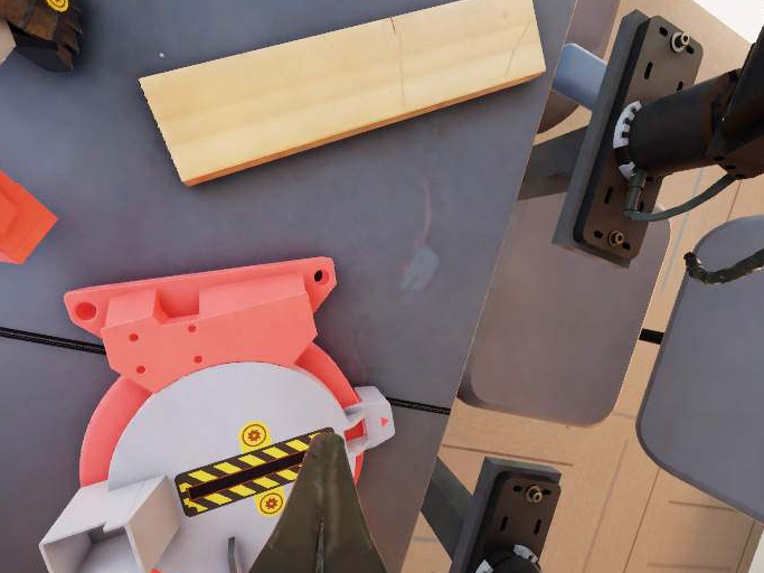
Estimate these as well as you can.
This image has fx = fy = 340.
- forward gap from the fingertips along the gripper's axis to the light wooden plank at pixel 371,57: 21.7 centimetres
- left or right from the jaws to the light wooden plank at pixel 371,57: right
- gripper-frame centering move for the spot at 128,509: 11.0 centimetres left, then 10.4 centimetres down
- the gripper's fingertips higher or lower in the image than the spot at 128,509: higher
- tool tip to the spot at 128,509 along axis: 4.1 centimetres
